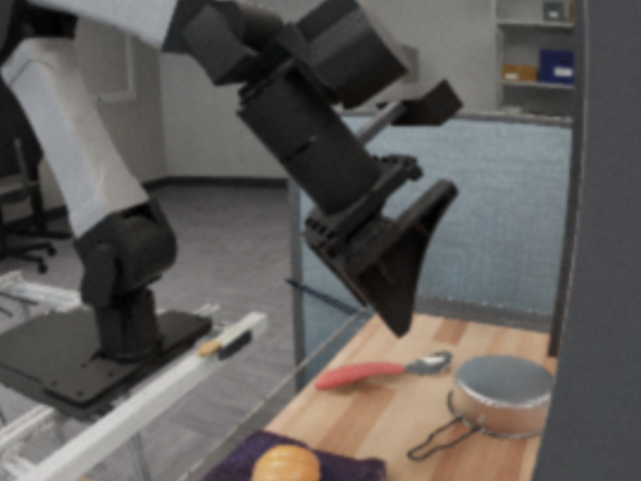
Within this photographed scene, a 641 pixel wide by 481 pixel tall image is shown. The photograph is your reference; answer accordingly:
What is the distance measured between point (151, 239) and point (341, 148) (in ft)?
0.65

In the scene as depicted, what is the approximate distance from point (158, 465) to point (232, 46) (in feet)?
3.49

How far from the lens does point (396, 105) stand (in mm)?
393

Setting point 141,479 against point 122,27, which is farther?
point 141,479

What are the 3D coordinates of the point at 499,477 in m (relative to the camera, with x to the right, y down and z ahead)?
(0.128, 0.163, 0.329)

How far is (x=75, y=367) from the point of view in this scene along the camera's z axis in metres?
0.47

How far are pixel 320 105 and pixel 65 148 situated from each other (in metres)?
0.24

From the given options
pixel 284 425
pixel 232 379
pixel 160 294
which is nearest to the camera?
pixel 284 425

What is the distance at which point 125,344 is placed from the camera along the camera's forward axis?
1.549 ft

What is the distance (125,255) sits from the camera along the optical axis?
17.02 inches

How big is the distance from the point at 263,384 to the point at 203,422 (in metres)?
0.24

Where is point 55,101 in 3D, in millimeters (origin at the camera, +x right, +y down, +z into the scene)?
(-238, -134, 432)

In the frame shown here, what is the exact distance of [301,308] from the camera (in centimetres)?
74.0

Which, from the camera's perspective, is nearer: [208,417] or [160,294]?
[208,417]

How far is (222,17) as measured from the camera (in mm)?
345

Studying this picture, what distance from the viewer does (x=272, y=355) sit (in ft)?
5.43

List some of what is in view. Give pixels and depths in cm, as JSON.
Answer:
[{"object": "silver metal pan", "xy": [506, 391], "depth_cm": 38.8}, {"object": "orange pumpkin", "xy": [279, 470], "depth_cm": 29.5}, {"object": "spoon", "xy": [346, 375], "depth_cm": 45.1}]

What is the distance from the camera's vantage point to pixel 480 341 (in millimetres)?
539
